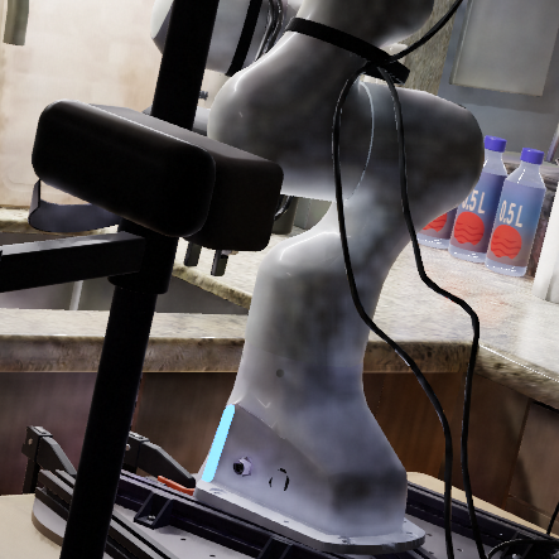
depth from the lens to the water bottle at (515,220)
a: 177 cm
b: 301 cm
b
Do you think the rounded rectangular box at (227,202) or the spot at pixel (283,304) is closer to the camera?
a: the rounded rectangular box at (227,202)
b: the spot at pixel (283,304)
a
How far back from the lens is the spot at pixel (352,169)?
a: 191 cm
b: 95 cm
a
